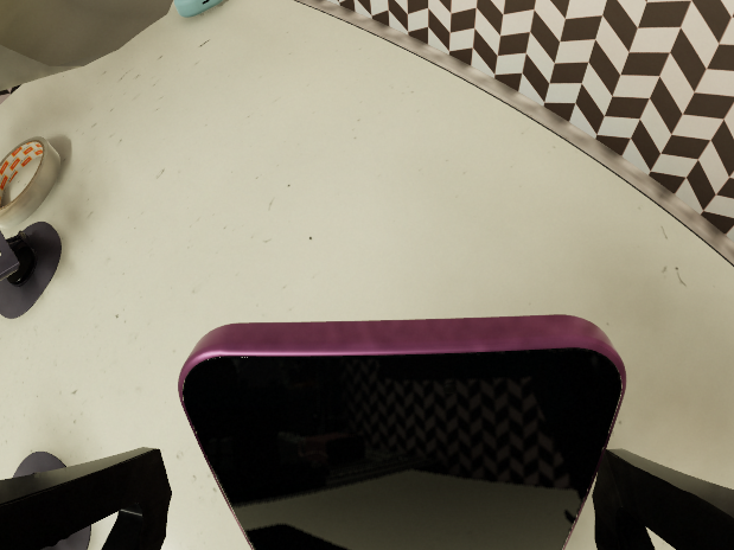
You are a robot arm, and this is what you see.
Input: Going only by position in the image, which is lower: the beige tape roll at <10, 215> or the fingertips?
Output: the fingertips
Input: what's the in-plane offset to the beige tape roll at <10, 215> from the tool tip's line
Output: 13.2 inches to the left; 2.0 inches up
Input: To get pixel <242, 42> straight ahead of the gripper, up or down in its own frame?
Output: up
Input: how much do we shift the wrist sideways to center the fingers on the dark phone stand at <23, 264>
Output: 11.6 inches to the left
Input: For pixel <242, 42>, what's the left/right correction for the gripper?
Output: 5.9 inches to the left
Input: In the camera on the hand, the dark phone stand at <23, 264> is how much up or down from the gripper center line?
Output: 0.5 inches up
